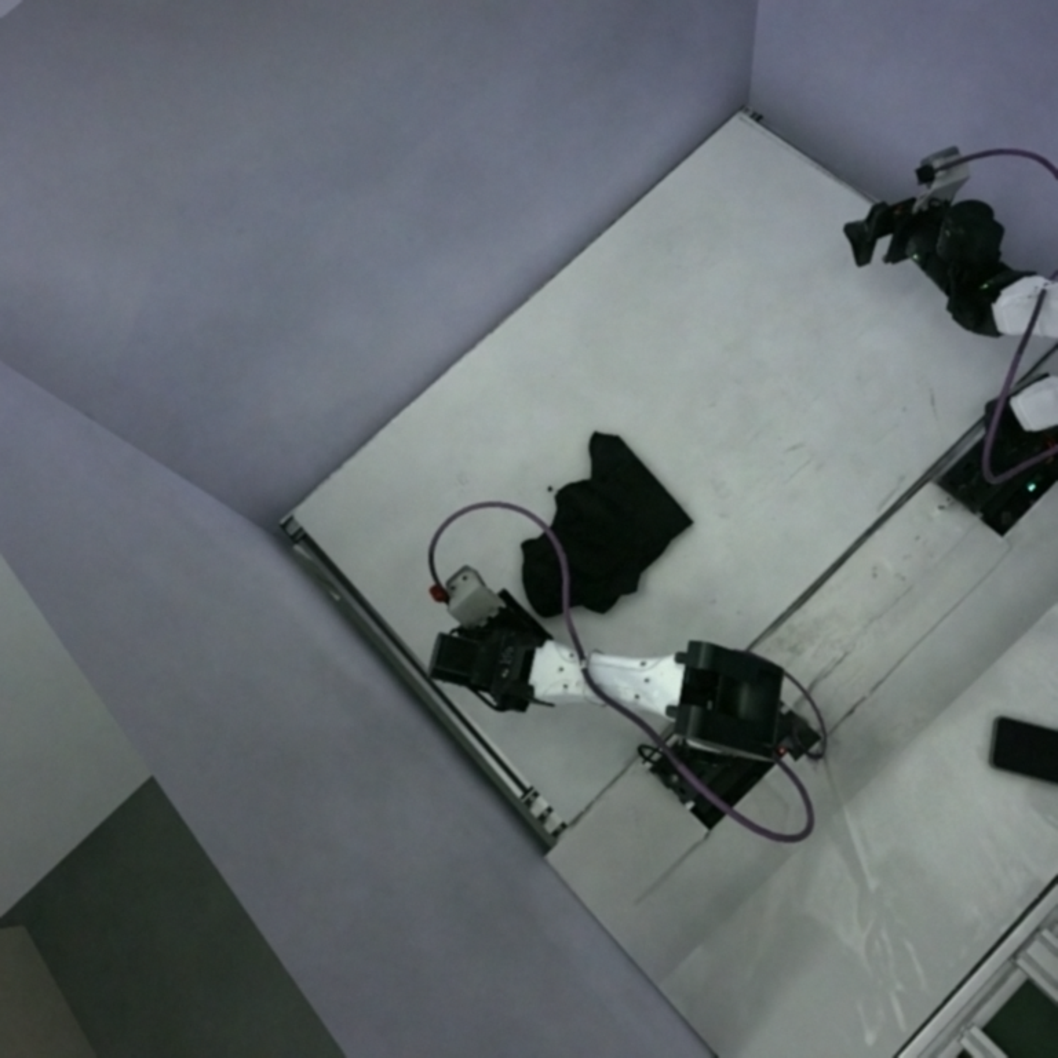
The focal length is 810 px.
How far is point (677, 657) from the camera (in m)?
0.78
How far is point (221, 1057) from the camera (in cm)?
186.6
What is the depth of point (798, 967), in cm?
106.4
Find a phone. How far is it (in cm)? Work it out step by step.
Pixel: (1020, 752)
Edge pixels: (1019, 776), (1033, 723)
Size in the image = sqrt((1033 - 1019)^2 + (776 - 723)^2) = 55 px
Real size: about 7.5 cm
Distance from the camera = focal length * real size / size in the image = 810 * 7.5 / 55 = 110.5 cm
